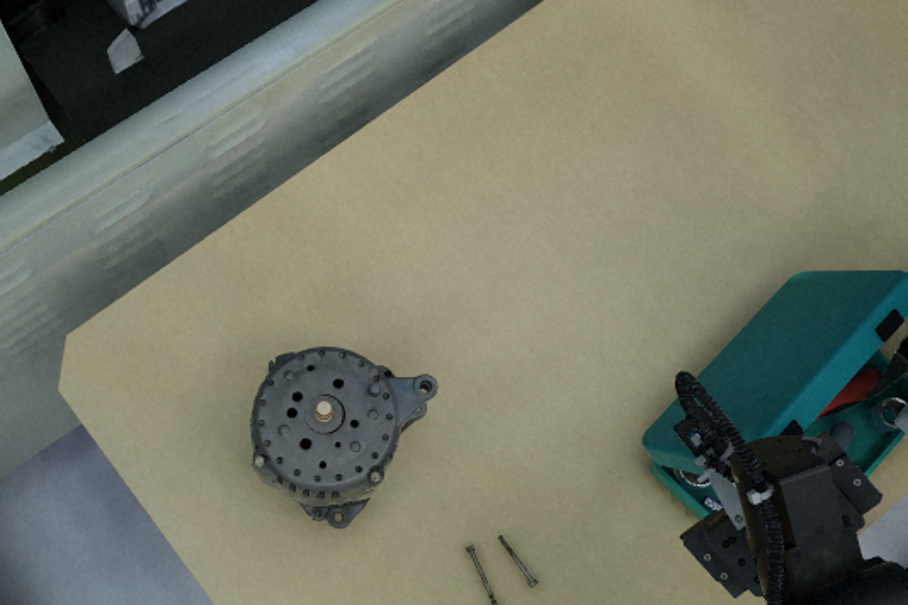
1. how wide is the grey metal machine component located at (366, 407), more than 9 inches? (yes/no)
No
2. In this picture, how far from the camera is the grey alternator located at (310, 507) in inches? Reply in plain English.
Maybe 45.8 inches.
